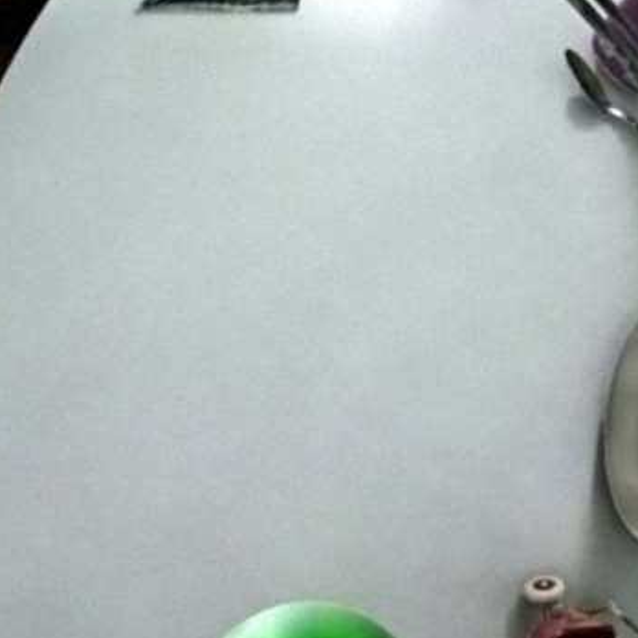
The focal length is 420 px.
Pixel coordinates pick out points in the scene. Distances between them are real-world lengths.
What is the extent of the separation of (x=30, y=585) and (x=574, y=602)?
30.7cm

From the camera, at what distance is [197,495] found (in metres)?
0.167

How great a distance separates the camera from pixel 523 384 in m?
0.183

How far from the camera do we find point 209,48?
209mm

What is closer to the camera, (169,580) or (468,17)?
(169,580)

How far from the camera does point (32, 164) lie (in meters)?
0.193

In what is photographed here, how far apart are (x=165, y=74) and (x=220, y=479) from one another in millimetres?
223

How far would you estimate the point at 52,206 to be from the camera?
0.189 meters

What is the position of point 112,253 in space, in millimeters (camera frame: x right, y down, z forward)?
(-99, -35, 185)

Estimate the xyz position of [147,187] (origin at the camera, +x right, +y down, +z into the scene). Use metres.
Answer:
(-0.084, -0.068, 0.191)

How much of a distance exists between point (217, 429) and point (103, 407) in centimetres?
5.6

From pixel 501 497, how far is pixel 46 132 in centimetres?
32.0

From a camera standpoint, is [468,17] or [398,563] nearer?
[398,563]

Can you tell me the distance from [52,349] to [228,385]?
9.3 centimetres

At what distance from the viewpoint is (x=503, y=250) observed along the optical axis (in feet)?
0.636

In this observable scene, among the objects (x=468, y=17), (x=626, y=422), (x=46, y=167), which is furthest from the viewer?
(x=468, y=17)

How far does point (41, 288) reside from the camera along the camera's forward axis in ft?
0.593

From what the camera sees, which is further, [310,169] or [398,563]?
[310,169]

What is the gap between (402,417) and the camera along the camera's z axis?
17.7cm

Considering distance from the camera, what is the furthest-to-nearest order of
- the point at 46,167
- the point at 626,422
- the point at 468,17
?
the point at 468,17, the point at 46,167, the point at 626,422

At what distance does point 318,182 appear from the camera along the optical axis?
195mm

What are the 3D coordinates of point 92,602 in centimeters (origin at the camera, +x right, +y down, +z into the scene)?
(-11.7, 14.0, 15.3)

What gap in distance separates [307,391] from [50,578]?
0.170 metres
